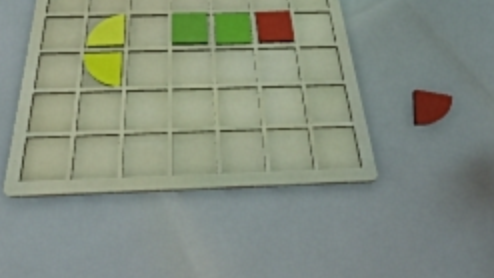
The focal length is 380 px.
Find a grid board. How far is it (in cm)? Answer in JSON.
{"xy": [55, 151], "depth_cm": 23.0}
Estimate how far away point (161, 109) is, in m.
0.24
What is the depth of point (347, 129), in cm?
24.2
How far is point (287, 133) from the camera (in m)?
0.24
